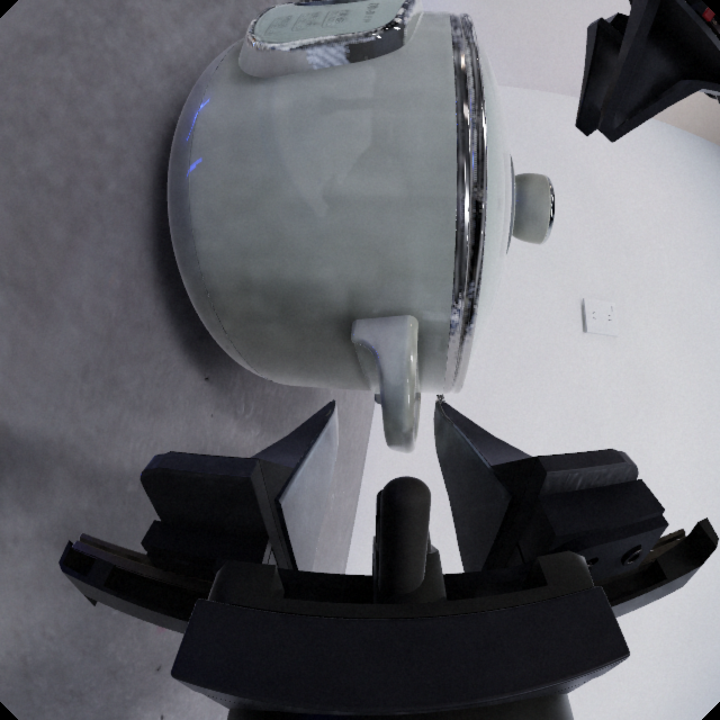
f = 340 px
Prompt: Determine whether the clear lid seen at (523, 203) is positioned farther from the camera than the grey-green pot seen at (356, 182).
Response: Yep

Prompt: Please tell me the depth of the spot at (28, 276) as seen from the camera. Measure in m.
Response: 0.076 m

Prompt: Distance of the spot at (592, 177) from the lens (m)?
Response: 0.780 m

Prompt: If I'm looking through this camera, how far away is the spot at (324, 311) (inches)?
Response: 4.9 in

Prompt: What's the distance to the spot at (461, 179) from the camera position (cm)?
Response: 8.9 cm

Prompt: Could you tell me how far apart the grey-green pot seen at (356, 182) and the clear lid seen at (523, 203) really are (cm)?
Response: 12.2 cm

